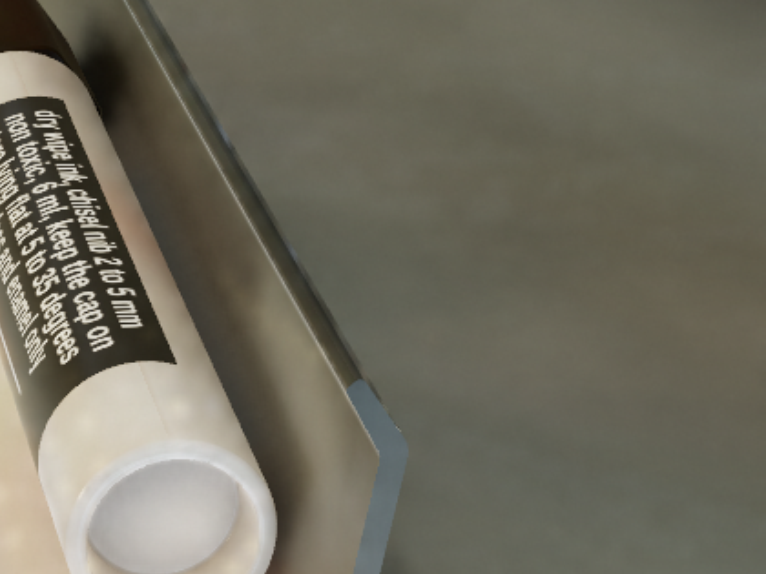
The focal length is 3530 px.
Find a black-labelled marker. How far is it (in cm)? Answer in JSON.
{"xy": [119, 451], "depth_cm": 27.2}
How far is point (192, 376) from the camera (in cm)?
28.5
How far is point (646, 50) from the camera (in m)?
0.686
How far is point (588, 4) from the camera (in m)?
0.712
